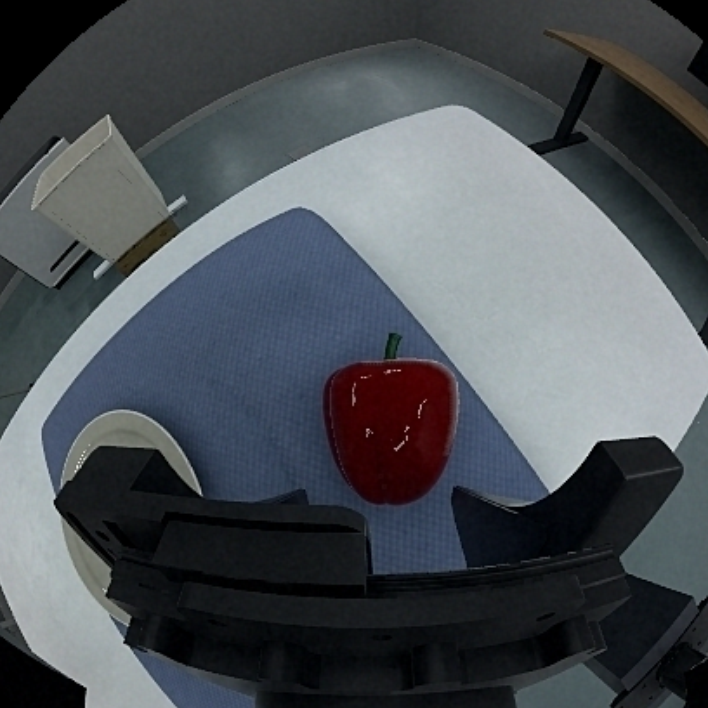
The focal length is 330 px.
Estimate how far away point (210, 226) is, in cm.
32.9
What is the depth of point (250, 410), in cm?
23.7
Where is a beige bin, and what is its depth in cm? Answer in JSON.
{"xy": [104, 188], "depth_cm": 61.4}
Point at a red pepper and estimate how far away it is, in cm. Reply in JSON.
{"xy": [384, 410], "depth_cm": 16.5}
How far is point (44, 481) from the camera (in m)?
0.264
